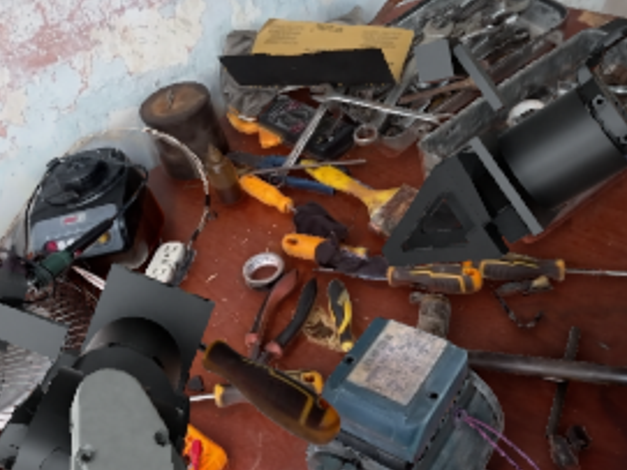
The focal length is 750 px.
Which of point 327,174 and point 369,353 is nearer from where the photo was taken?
point 369,353

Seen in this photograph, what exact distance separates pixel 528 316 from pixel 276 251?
27.5 centimetres

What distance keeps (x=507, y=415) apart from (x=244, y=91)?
0.56 meters

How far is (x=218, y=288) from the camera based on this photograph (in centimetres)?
83.7

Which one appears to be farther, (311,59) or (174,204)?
(174,204)

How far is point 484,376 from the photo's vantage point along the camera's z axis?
0.71 meters

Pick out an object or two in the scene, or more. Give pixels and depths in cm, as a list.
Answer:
- yellow grey screwdriver (519, 272): 76.2 cm
- electric motor (385, 369): 54.4 cm
- sandpaper sheet (308, 65): 91.4 cm
- hammer (579, 371): 66.9 cm

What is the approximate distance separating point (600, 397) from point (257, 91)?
574 mm

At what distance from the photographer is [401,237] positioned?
50.8 centimetres

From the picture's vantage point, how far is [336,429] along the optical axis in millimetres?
471

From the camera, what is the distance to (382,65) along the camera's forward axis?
0.90 metres

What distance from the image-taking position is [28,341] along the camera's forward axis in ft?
1.37

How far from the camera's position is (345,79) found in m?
0.94

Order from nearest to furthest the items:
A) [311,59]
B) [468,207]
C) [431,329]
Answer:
[468,207] < [431,329] < [311,59]

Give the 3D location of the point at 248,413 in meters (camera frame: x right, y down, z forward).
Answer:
(-0.062, 0.166, 0.715)

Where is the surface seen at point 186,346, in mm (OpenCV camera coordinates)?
(-75, 65, 442)

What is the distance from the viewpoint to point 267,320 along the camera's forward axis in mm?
787

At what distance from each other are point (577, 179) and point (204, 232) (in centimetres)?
53.0
